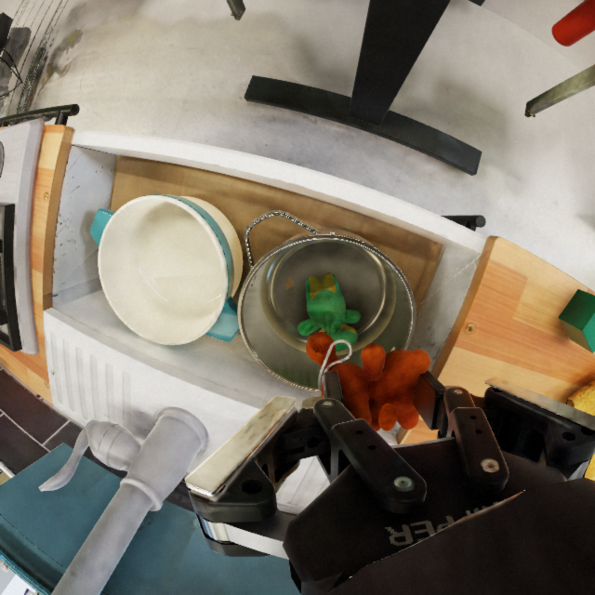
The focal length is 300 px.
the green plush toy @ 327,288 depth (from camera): 0.246 m.
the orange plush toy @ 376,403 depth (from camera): 0.154 m.
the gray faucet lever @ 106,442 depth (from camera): 0.156 m.
